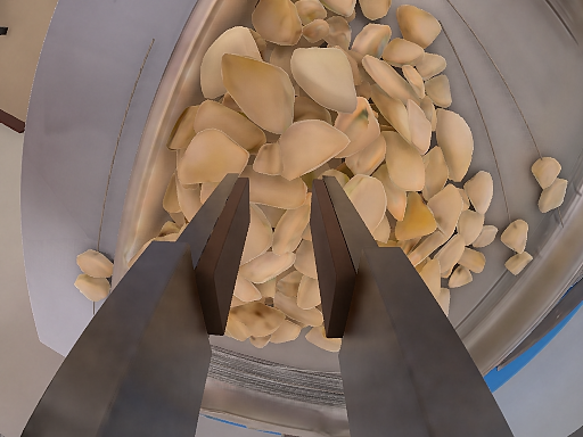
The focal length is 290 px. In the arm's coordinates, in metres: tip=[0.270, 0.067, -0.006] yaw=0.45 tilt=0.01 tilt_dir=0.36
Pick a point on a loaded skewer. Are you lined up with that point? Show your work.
Loaded skewer: pixel (542, 170)
Going straight down, the gripper lands at: (281, 158)
Error right in the image ≈ 0.223 m
Error up in the image ≈ -0.001 m
Image right, in the arm's axes = (cos(yaw), sin(yaw)) = (cos(0.45), sin(0.45)) = (0.900, 0.435)
Image up, in the arm's axes = (-sin(yaw), cos(yaw)) = (-0.435, 0.900)
Move = error right × image right + error up × image up = 0.223 × (0.900, 0.435) + (-0.001) × (-0.435, 0.900) = (0.201, 0.096) m
New position = tip + move = (0.270, 0.067) + (0.201, 0.096) = (0.471, 0.163) m
Distance to move = √(0.201² + 0.096²) = 0.223 m
Lined up (within 0.02 m)? 0.223 ≥ 0.02, so no
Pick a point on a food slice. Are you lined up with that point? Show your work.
Food slice: pixel (323, 74)
Going straight down, the gripper lands at: (281, 158)
Error right in the image ≈ 0.019 m
Error up in the image ≈ 0.040 m
Image right, in the arm's axes = (cos(yaw), sin(yaw)) = (cos(0.45), sin(0.45)) = (0.900, 0.435)
Image up, in the arm's axes = (-sin(yaw), cos(yaw)) = (-0.435, 0.900)
Move = error right × image right + error up × image up = 0.019 × (0.900, 0.435) + 0.040 × (-0.435, 0.900) = (0.000, 0.044) m
New position = tip + move = (0.270, 0.067) + (0.000, 0.044) = (0.270, 0.111) m
Distance to move = √(0.000² + 0.044²) = 0.044 m
Lined up (within 0.02 m)? 0.044 ≥ 0.02, so no
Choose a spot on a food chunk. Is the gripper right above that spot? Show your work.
Food chunk: pixel (427, 32)
Going straight down, the gripper lands at: (281, 158)
Error right in the image ≈ 0.085 m
Error up in the image ≈ 0.078 m
Image right, in the arm's axes = (cos(yaw), sin(yaw)) = (cos(0.45), sin(0.45)) = (0.900, 0.435)
Image up, in the arm's axes = (-sin(yaw), cos(yaw)) = (-0.435, 0.900)
Move = error right × image right + error up × image up = 0.085 × (0.900, 0.435) + 0.078 × (-0.435, 0.900) = (0.043, 0.107) m
New position = tip + move = (0.270, 0.067) + (0.043, 0.107) = (0.313, 0.174) m
Distance to move = √(0.043² + 0.107²) = 0.115 m
Lined up (within 0.02 m)? 0.115 ≥ 0.02, so no
